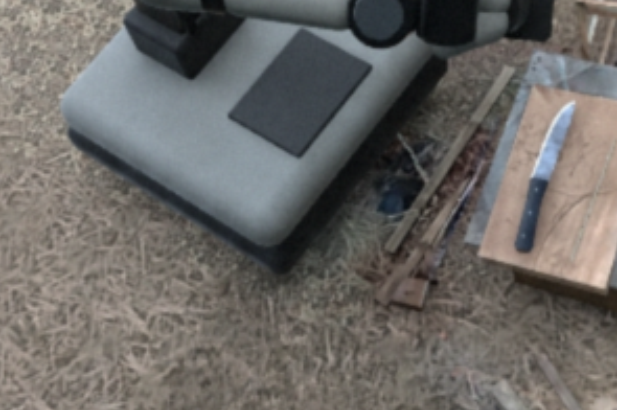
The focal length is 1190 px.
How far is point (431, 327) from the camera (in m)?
1.933
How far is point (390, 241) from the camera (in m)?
1.994
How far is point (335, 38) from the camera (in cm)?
194.4
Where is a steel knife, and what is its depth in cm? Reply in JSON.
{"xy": [532, 218], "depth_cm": 174.8}
